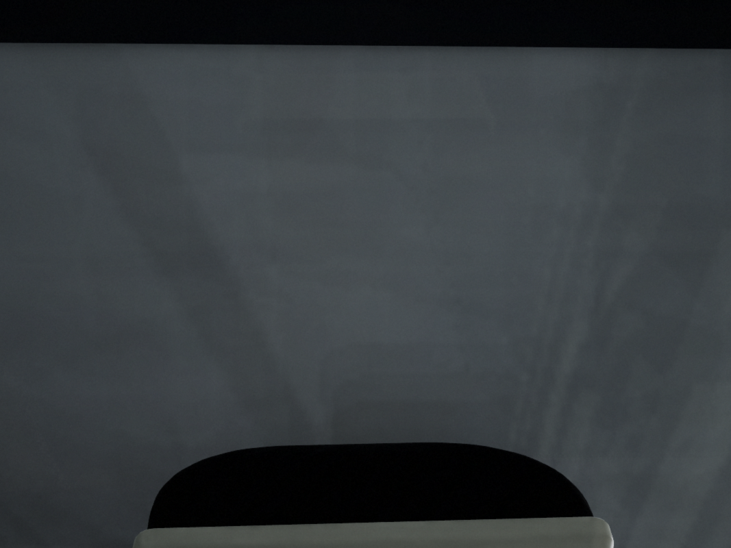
### How far is point <53, 1> from point <671, 443>?
(A) 0.067 meters
(B) 0.134 meters
B

### How far is point <514, 4> from point <462, 195>?
(A) 0.028 meters
(B) 0.059 meters
A

### How far is point <336, 244> from point <131, 72>?
(A) 0.086 meters
(B) 0.056 meters
(C) 0.037 meters
C

### Point <53, 1> vs point <336, 244>: is the first one farther from the camera?
(A) Yes
(B) No
B

### What depth does the camera see point <671, 443> at?
(A) 0.617 meters
(B) 0.297 meters
(C) 0.143 meters
C

### What is the depth value of point <131, 72>?
(A) 0.058 meters
(B) 0.087 meters
(C) 0.038 meters
B

